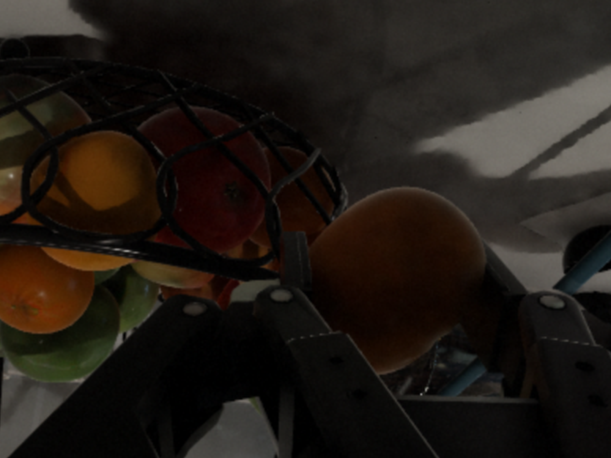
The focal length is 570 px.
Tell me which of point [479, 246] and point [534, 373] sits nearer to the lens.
point [534, 373]
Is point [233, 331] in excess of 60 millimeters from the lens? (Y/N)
Y
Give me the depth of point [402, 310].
roughly 131 millimeters
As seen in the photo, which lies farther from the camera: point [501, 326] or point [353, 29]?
point [353, 29]
